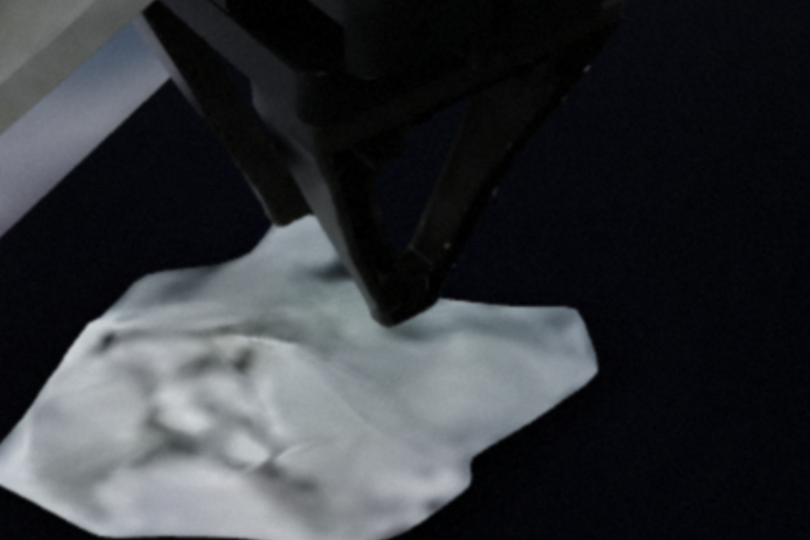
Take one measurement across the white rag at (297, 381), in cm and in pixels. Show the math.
Physical size ≈ 14.0 cm
Edge pixels: (59, 365), (562, 400)
Apparent size = sqrt((562 - 59)^2 + (400 - 365)^2) = 504 px
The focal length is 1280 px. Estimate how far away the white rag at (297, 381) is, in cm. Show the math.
Depth = focal length * physical size / apparent size = 1280 * 14.0 / 504 = 35.6 cm
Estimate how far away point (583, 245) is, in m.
0.403
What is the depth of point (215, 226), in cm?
40.8
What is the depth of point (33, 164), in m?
0.437
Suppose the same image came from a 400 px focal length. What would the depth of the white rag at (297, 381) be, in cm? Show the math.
Depth = focal length * physical size / apparent size = 400 * 14.0 / 504 = 11.1 cm
